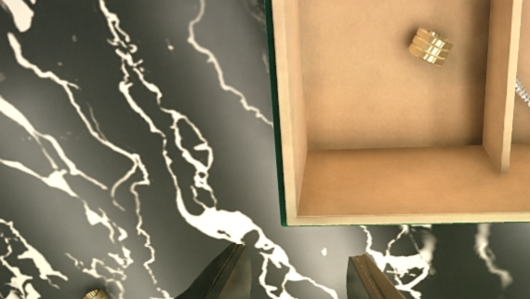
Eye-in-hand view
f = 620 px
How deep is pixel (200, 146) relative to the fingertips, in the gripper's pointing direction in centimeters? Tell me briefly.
9 cm more.
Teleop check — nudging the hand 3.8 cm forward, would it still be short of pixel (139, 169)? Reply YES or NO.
YES
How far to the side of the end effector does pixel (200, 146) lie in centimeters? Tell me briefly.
Best guess: 4 cm to the left.
